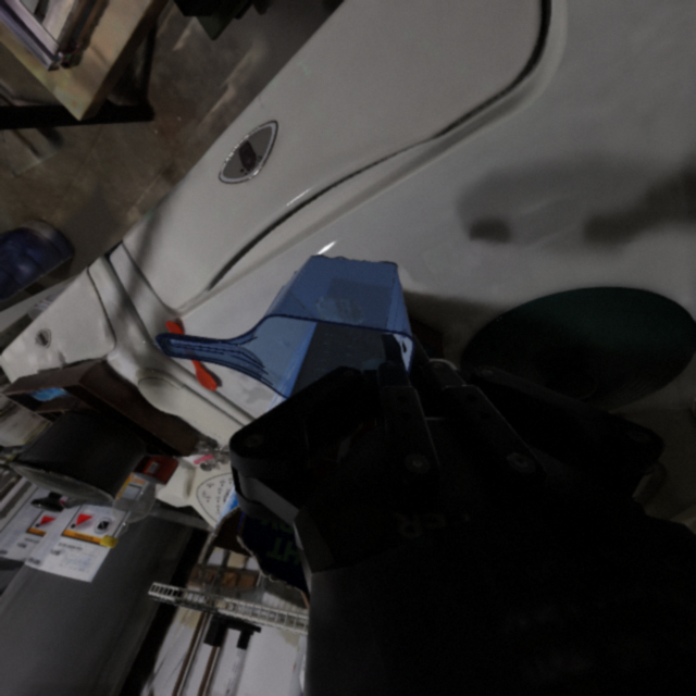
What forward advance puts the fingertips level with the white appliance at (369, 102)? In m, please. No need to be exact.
~0.17 m

